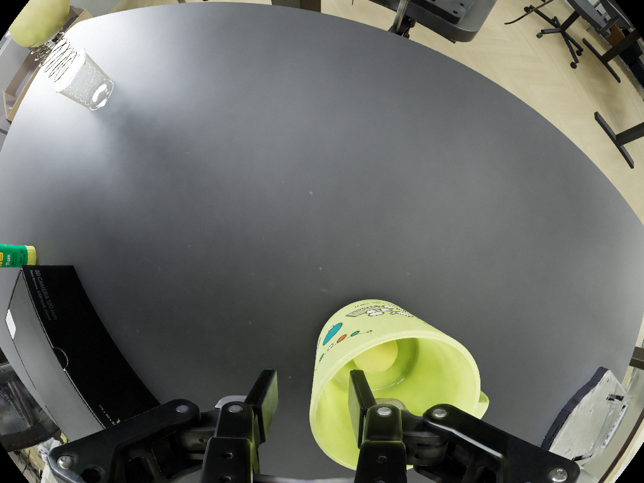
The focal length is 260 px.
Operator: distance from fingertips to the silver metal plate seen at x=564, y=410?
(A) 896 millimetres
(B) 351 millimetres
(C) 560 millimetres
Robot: (B)
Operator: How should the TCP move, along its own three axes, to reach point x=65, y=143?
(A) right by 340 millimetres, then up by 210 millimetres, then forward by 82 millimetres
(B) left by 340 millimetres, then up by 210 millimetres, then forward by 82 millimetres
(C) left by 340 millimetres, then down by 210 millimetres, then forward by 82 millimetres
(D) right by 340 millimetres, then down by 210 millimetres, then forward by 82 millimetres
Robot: (B)
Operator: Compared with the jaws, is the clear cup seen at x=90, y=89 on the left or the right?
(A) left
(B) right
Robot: (A)
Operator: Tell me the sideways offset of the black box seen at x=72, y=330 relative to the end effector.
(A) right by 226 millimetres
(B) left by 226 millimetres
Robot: (B)
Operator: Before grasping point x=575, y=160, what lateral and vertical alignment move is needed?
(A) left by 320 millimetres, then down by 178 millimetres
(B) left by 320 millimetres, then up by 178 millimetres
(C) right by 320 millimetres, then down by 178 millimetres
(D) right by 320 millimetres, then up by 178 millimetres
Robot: (D)
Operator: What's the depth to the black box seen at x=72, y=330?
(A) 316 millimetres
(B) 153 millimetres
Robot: (B)
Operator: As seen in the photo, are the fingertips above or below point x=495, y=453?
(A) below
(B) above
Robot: (B)
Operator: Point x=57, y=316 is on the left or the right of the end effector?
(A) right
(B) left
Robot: (B)
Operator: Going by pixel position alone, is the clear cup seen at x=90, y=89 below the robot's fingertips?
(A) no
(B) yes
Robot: (A)
